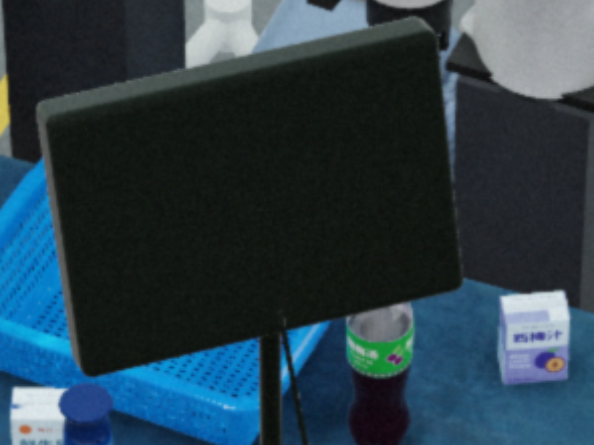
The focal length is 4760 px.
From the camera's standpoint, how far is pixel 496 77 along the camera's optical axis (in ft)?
15.266

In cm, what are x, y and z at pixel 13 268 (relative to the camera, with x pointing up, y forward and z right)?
(-4.5, 463.0, -27.6)

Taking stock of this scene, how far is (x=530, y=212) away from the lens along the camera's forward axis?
15.576ft

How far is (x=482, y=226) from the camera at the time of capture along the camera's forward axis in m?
4.790

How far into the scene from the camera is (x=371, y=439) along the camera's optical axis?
14.807 feet

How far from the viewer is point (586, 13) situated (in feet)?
15.060

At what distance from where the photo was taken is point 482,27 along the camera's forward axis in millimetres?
4662

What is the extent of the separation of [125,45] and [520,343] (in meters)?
0.558

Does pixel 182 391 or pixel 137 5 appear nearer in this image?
pixel 182 391

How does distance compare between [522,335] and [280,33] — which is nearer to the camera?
[522,335]

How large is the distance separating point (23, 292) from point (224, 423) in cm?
28.6

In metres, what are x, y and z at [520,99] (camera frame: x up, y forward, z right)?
(0.120, 4.649, 0.218)

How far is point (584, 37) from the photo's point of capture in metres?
4.606

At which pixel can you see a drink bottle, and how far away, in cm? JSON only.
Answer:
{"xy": [381, 407], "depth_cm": 448.8}

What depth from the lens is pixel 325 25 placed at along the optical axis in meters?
4.963

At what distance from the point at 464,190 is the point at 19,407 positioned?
0.577m

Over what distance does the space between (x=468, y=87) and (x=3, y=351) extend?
20.76 inches
